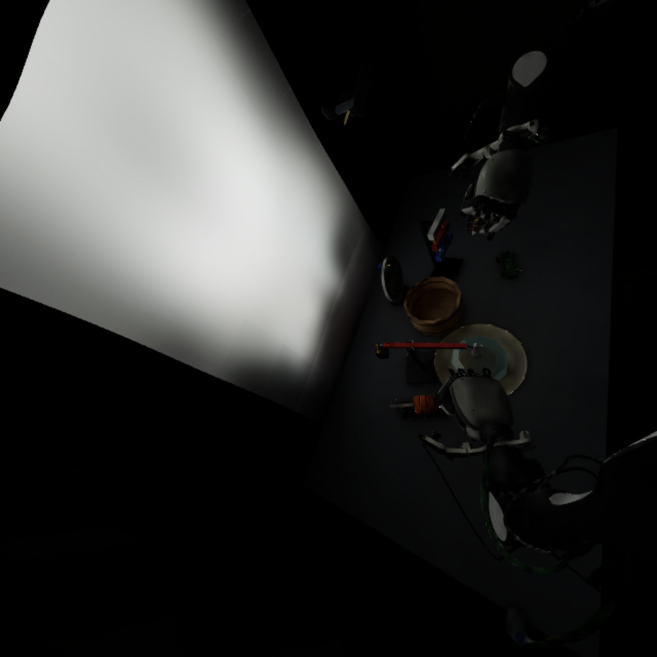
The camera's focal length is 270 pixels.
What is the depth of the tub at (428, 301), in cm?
77.6
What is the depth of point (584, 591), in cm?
44.0
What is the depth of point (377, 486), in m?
0.668
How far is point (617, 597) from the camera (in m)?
0.287
